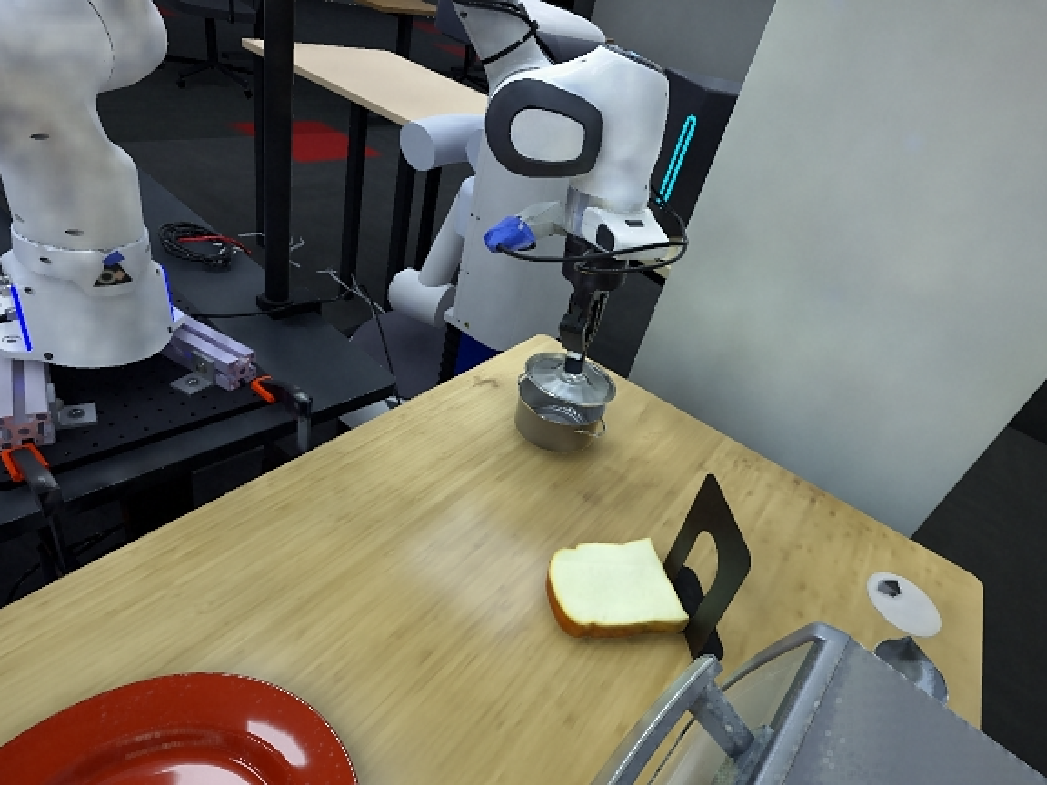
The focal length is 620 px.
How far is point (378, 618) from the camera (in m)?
0.561
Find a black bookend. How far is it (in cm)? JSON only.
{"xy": [702, 635], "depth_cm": 59.8}
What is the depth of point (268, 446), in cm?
88.2
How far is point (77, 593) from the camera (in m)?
0.510
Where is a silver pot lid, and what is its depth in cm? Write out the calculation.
Location: (597, 389)
Endpoints: (525, 364), (616, 394)
Size in the image = sqrt((616 - 525)^2 + (394 - 364)^2) = 96 px
Physical size: about 12.0 cm
Depth = focal length * physical size / size in the image = 620 * 12.0 / 96 = 77.5 cm
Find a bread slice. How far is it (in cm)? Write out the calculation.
Location: (602, 582)
Endpoints: (547, 595), (670, 584)
Size in the image = sqrt((670 - 547)^2 + (595 - 584)^2) = 123 px
Physical size: about 13.3 cm
Depth = focal length * physical size / size in the image = 620 * 13.3 / 123 = 67.0 cm
